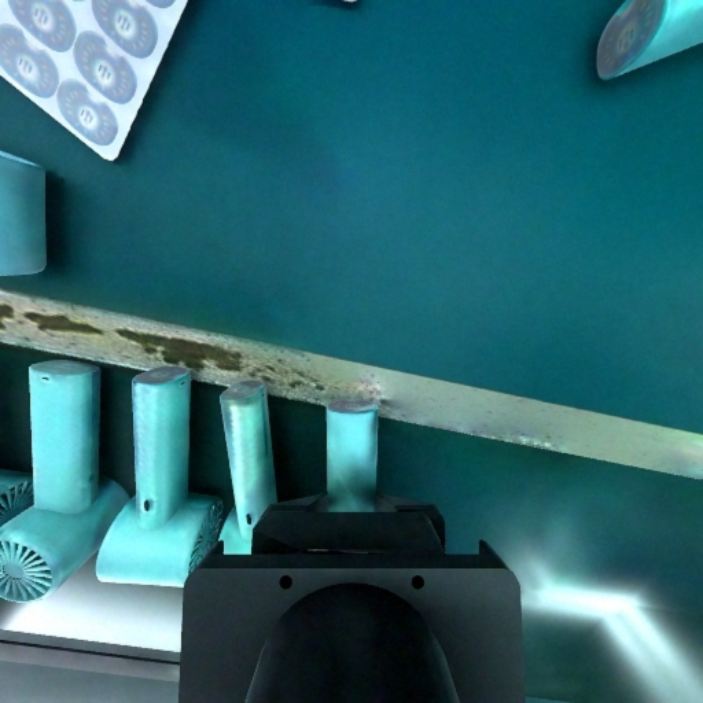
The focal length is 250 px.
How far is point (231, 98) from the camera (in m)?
0.12
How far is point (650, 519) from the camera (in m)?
0.21
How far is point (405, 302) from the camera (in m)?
0.15
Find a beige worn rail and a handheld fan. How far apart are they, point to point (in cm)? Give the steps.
Beige worn rail: at (614, 444), depth: about 18.2 cm
Handheld fan: at (360, 422), depth: about 13.9 cm
Gap in the image plane: about 19.0 cm
Depth gap = 18.2 - 13.9 = 4.3 cm
Total distance = sqrt(gap in the image plane^2 + depth gap^2) = sqrt(19.0^2 + 4.3^2) = 19.5 cm
